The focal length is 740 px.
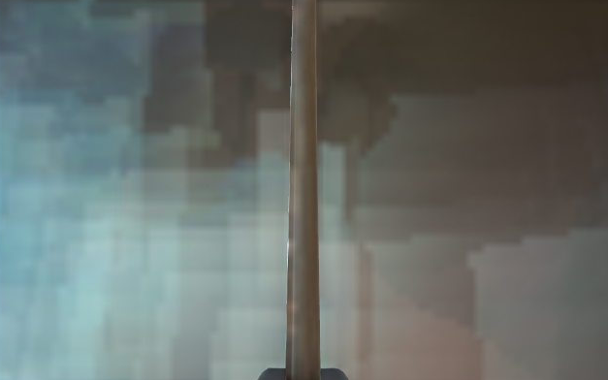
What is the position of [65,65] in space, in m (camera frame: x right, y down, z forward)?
(-0.069, -0.036, 0.215)

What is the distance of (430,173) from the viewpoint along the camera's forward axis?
7.72 inches

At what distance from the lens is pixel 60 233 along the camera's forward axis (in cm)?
18.7

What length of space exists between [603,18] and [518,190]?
70mm

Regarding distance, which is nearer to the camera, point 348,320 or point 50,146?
point 348,320

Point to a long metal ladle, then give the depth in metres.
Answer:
(304, 91), 0.132 metres

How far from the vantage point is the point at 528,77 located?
0.213 meters

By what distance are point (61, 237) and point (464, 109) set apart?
0.113m

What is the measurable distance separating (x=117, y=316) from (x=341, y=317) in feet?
0.173

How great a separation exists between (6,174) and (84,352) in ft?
0.183

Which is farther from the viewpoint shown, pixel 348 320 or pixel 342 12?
pixel 342 12

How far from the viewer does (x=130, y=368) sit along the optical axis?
0.169 meters

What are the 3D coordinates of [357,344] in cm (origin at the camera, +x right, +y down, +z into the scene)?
(1.2, 3.6, 17.2)

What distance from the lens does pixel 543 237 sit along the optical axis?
0.186m

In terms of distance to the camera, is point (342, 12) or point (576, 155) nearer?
point (576, 155)

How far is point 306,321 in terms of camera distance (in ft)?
0.364

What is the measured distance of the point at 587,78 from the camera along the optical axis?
0.697ft

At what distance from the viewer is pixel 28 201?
19.2 centimetres
